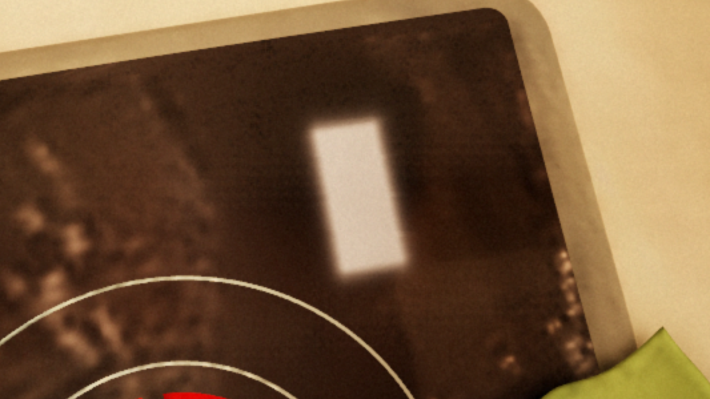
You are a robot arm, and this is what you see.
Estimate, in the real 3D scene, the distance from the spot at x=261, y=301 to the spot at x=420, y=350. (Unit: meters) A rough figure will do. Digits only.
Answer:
0.03
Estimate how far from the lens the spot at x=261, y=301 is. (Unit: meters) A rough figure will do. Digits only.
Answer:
0.17
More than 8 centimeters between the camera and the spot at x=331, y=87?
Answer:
Yes.
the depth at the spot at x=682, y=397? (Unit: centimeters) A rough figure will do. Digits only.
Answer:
17
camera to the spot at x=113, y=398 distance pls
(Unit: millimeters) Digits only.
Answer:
164
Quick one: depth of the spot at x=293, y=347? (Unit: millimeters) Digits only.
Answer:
168
